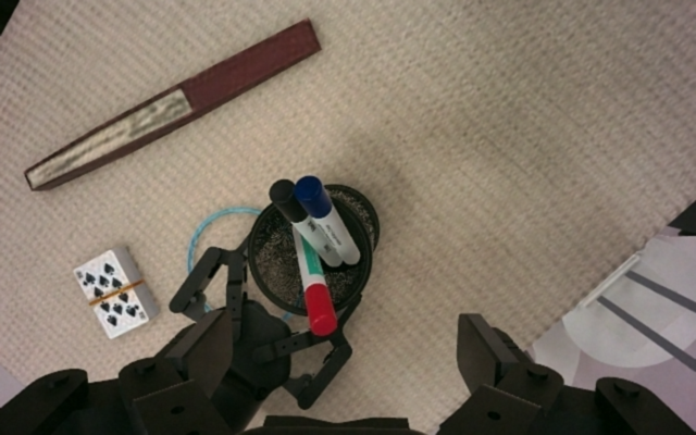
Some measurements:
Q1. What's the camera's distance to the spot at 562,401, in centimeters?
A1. 9.3 cm.

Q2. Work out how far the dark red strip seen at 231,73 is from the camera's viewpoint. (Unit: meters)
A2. 0.349 m.

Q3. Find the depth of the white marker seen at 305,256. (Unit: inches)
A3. 11.7 in.

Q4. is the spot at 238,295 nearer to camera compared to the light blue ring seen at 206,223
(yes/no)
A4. Yes.

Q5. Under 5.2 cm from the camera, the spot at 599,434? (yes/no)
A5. No.

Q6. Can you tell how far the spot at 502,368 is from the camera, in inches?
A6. 4.1 in.

